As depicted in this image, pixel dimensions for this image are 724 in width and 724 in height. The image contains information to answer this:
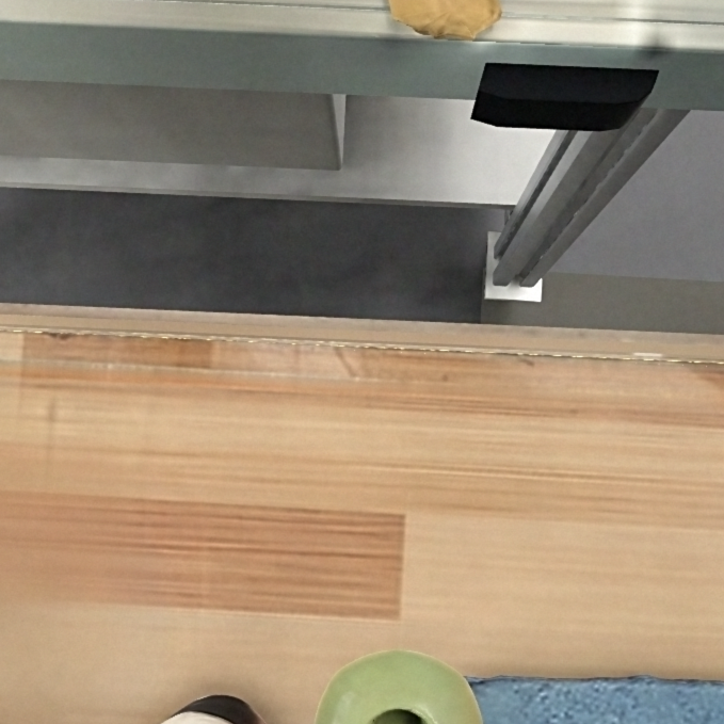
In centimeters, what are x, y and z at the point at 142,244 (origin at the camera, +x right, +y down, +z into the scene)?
(-22.3, -11.8, 75.3)

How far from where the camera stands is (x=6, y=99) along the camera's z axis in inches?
19.28

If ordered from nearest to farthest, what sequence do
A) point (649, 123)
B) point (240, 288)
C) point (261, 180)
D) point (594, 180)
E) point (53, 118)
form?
point (649, 123)
point (594, 180)
point (53, 118)
point (261, 180)
point (240, 288)

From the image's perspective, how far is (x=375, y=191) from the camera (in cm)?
57.5

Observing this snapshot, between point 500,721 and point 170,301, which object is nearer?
point 500,721

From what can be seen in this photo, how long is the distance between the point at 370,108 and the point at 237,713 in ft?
1.629

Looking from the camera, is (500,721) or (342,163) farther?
(342,163)

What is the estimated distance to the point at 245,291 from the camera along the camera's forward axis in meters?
0.744

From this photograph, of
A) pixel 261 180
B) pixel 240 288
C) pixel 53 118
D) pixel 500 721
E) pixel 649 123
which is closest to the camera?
pixel 500 721

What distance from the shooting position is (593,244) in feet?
2.432

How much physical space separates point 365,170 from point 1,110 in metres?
0.256

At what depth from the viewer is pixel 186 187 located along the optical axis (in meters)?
0.579

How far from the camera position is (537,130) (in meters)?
0.578

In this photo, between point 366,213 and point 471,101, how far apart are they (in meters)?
0.195

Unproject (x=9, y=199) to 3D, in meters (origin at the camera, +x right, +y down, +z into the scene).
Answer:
(-0.360, -0.164, 0.763)

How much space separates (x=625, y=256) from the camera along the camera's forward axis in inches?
29.09

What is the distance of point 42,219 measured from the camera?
0.759 m

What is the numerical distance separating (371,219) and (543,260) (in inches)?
8.92

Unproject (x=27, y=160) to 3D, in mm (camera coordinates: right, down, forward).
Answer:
(-261, -156, 585)

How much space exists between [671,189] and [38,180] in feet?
1.942

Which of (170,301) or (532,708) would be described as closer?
(532,708)

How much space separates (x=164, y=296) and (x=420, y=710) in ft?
2.268

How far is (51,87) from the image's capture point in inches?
18.52
